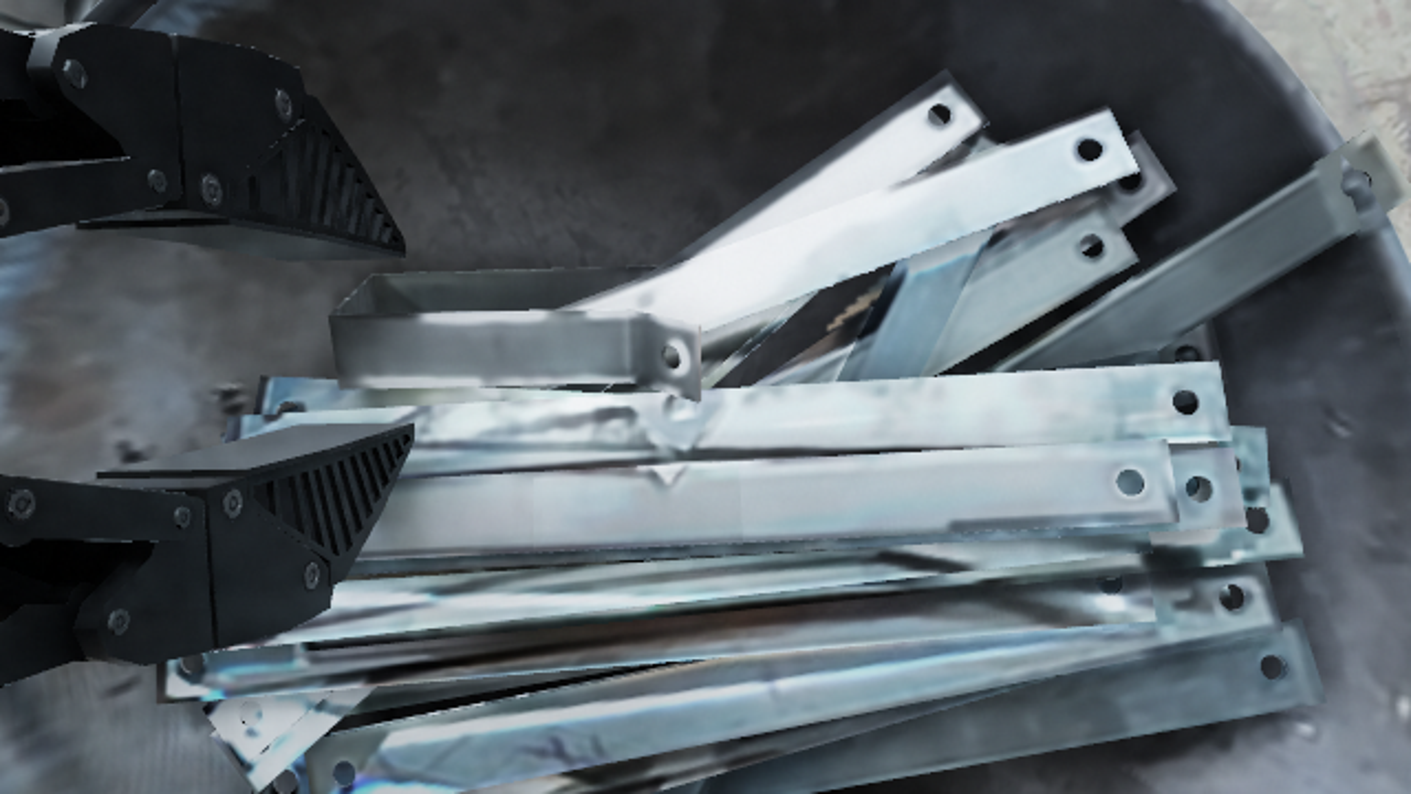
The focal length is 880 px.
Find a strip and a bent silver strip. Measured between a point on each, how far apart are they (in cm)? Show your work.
Strip: pixel (1002, 181), depth: about 21.9 cm
Bent silver strip: pixel (519, 323), depth: about 21.2 cm
Gap in the image plane: about 12.3 cm
Depth gap = 21.9 - 21.2 = 0.7 cm
Total distance = sqrt(gap in the image plane^2 + depth gap^2) = sqrt(12.3^2 + 0.7^2) = 12.3 cm
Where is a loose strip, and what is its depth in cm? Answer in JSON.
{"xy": [1282, 534], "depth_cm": 20.2}
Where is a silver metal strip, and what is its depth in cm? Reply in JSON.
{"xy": [1218, 514], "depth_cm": 19.5}
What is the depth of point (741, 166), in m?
0.27
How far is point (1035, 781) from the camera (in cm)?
24.0
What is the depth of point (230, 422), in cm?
21.9
